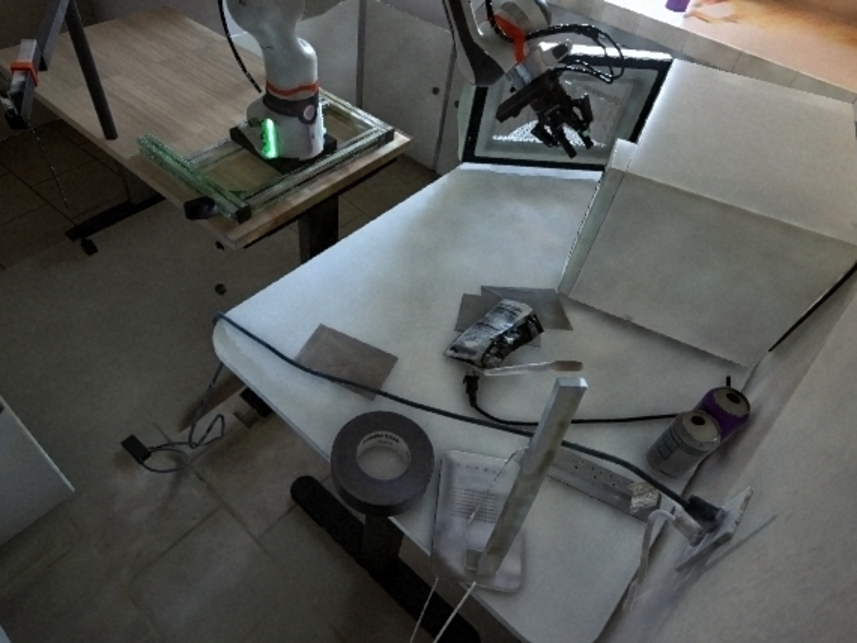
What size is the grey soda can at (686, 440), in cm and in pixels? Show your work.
True span ~ 12.6 cm
Edges: (655, 472), (711, 416)
Span in pixels = sqrt((711 - 655)**2 + (472 - 416)**2) = 79 px
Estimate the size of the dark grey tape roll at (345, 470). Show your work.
True span ~ 15.9 cm
Edges: (382, 411), (382, 516)
Span in pixels = 516 - 411 = 105 px
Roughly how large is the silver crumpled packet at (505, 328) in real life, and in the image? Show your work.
True span ~ 16.4 cm
Edges: (464, 362), (532, 307)
Span in pixels = sqrt((532 - 464)**2 + (362 - 307)**2) = 87 px
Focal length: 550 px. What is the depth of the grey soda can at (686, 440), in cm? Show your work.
Depth = focal length * true span / span in pixels = 550 * 12.6 / 79 = 87.7 cm
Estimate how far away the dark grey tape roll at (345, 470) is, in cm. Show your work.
Depth = focal length * true span / span in pixels = 550 * 15.9 / 105 = 83.3 cm
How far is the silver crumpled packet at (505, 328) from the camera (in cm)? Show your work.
Depth = focal length * true span / span in pixels = 550 * 16.4 / 87 = 103.7 cm
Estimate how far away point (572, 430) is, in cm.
93.8
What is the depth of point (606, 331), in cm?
109.2
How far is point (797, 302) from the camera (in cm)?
90.4
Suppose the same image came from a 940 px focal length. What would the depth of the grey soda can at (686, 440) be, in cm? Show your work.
Depth = focal length * true span / span in pixels = 940 * 12.6 / 79 = 149.9 cm
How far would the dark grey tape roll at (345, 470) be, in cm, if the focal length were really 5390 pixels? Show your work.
Depth = focal length * true span / span in pixels = 5390 * 15.9 / 105 = 816.2 cm
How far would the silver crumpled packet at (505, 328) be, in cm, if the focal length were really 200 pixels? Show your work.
Depth = focal length * true span / span in pixels = 200 * 16.4 / 87 = 37.7 cm
